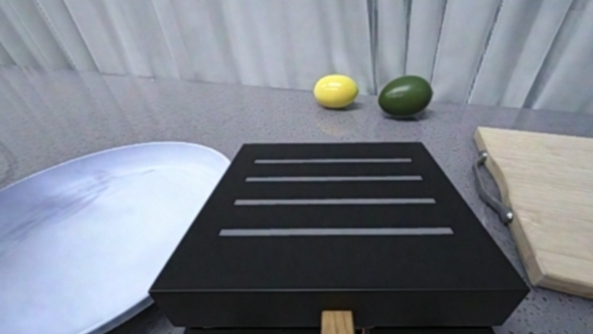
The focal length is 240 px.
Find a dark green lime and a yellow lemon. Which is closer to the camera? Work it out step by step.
Dark green lime: pixel (402, 91), depth ≈ 36.5 cm
Yellow lemon: pixel (341, 85), depth ≈ 40.6 cm
Depths: 36.5 < 40.6
Closer to the camera: dark green lime
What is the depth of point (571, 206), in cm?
20.9
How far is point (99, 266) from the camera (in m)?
0.182
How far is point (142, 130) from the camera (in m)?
0.381
